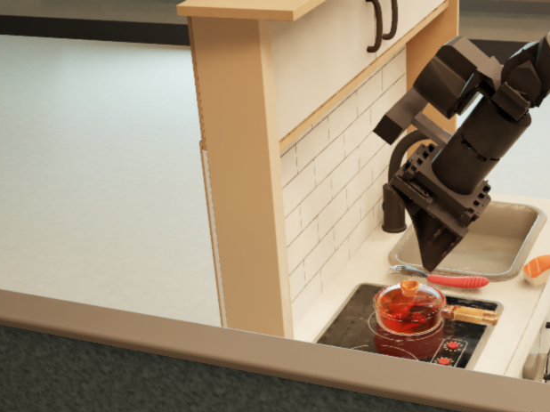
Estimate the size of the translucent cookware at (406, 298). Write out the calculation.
Actual span ≈ 8.2 cm
Edges: (375, 298), (444, 298)
Span in pixels = 444 − 375 = 69 px
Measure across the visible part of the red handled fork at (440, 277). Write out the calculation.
Actual span ≈ 13.3 cm
Edges: (388, 270), (486, 285)
Span in pixels = √((486 − 388)² + (285 − 270)²) = 99 px
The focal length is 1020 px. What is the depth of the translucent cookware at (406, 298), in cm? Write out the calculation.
Depth = focal length × actual span ÷ span in pixels = 1020 × 8.2 ÷ 69 = 121.2 cm
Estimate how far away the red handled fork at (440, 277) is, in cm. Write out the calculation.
Depth = focal length × actual span ÷ span in pixels = 1020 × 13.3 ÷ 99 = 137.0 cm
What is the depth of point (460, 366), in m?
1.159
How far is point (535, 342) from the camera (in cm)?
130.2
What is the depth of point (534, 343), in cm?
129.7
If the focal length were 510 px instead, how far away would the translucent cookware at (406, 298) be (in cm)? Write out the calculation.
Depth = focal length × actual span ÷ span in pixels = 510 × 8.2 ÷ 69 = 60.6 cm
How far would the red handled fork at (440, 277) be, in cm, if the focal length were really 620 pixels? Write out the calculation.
Depth = focal length × actual span ÷ span in pixels = 620 × 13.3 ÷ 99 = 83.3 cm
